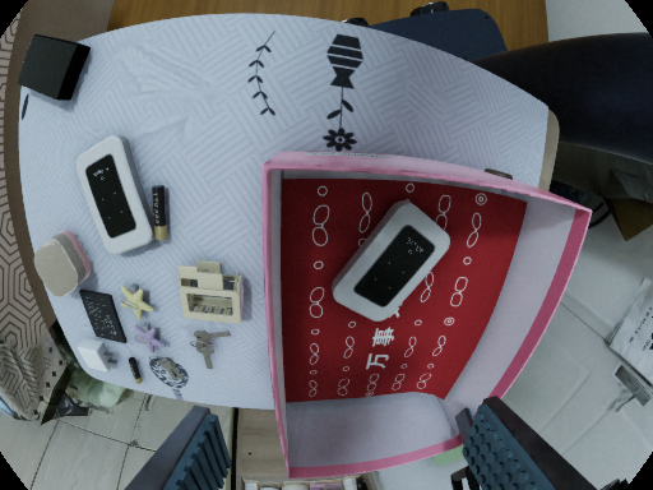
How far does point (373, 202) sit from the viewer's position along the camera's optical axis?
7.36 inches

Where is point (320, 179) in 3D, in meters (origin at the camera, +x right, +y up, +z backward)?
(-0.004, 0.044, -0.174)

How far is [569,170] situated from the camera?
61.1 centimetres

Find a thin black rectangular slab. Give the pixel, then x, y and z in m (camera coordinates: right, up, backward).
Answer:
[97, 308], at (-0.244, -0.067, -0.204)

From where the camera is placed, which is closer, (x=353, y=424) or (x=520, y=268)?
(x=520, y=268)

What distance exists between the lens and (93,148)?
0.462 feet

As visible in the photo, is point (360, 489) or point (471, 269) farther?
point (360, 489)

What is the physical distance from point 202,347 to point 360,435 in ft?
0.646

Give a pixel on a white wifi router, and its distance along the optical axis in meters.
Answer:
(126,209), 0.165 meters

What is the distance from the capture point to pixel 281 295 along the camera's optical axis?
0.203 meters

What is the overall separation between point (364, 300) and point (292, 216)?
0.084 metres

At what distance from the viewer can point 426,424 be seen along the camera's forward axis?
9.93 inches

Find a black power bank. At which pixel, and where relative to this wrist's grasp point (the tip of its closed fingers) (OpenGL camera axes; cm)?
[68,88], offset (-22.1, 18.6, -5.1)

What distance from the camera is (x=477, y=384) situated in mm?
217

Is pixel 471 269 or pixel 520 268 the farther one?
pixel 471 269

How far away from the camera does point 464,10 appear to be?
0.449m

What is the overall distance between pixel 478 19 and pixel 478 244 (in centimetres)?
73.2

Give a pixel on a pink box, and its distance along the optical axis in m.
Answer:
[384,429], 0.250 m

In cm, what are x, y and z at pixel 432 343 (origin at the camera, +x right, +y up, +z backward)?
(11.0, -10.2, -24.6)

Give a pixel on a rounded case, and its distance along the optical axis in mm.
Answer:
[66, 267], 161 mm

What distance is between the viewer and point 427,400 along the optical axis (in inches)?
11.29

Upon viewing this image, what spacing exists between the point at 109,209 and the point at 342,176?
0.187 meters
